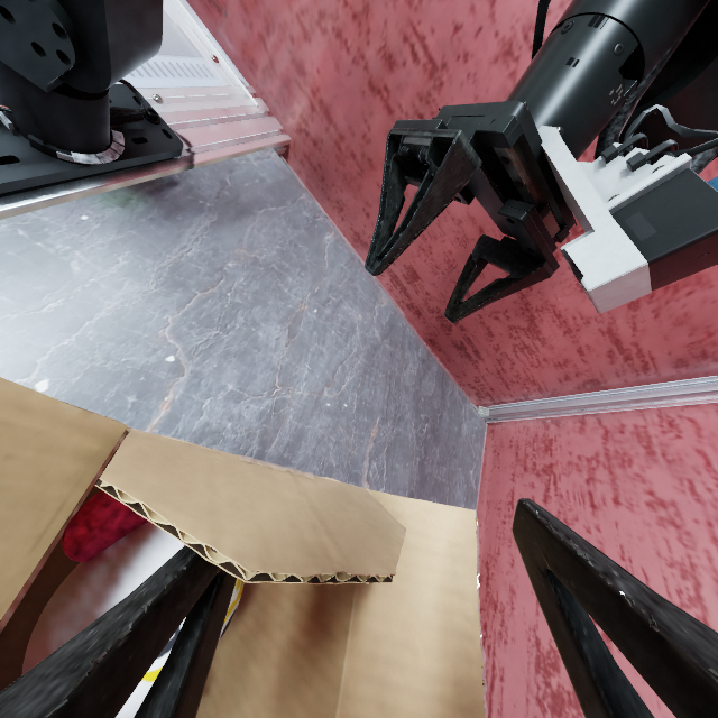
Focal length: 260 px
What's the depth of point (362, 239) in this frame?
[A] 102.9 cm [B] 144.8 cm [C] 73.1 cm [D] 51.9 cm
D

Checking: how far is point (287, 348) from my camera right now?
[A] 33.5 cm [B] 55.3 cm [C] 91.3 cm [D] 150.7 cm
A

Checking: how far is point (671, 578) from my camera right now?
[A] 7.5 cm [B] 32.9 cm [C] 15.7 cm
B

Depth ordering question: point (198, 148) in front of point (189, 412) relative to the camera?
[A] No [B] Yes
A

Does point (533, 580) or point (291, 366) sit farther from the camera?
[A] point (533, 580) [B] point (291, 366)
B

